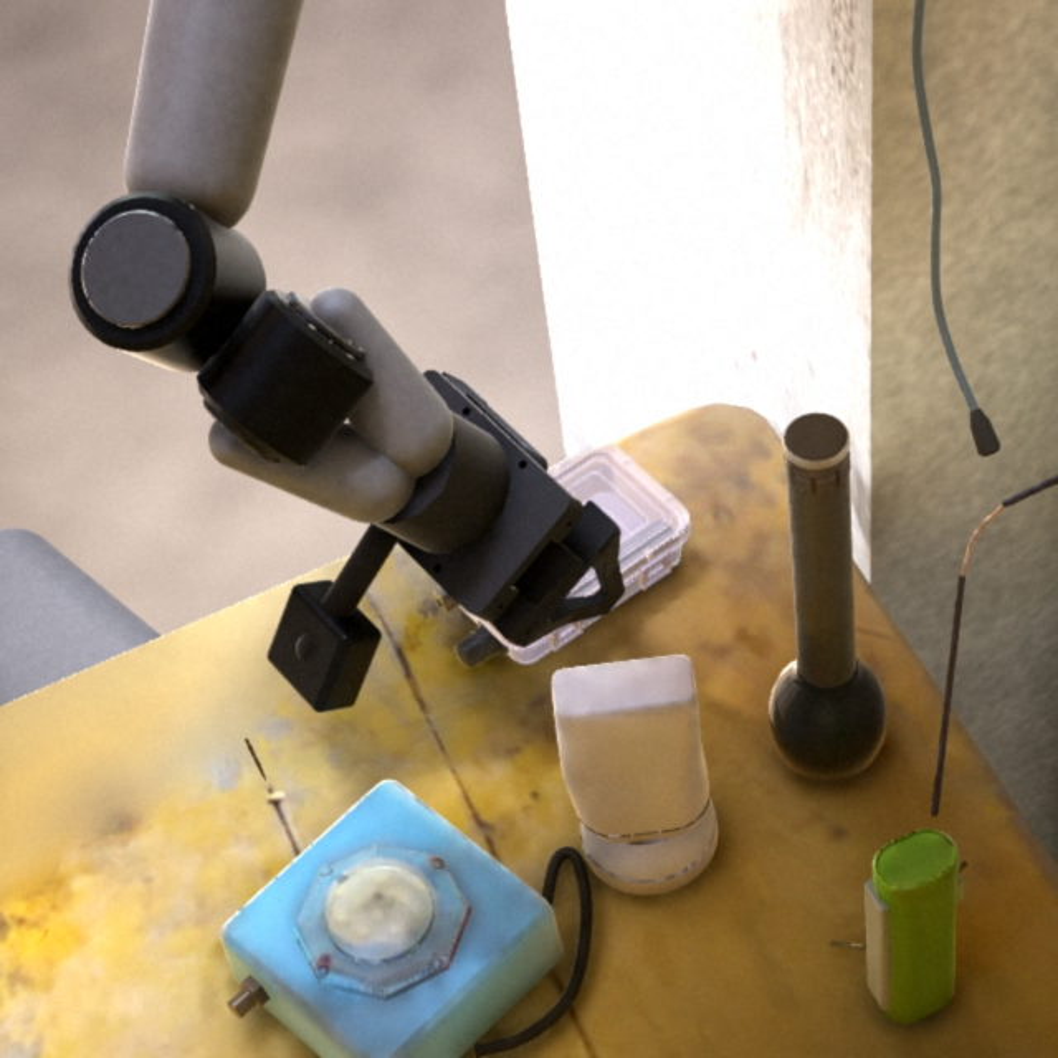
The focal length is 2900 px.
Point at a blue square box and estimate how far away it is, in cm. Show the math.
Pixel: (344, 954)
Endpoints: (266, 884), (574, 999)
Size in pixels = √((574 - 266)² + (999 - 884)²) = 329 px
Real size ≈ 13.6 cm
Depth = focal length · real size / size in pixels = 2900 · 13.6 / 329 = 119.9 cm
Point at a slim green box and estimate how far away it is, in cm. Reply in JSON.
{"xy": [916, 918], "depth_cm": 110.3}
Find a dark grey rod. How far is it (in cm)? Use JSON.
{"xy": [807, 731], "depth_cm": 121.9}
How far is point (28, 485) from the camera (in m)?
2.422
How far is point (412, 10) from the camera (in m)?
2.740
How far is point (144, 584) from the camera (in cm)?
234.2
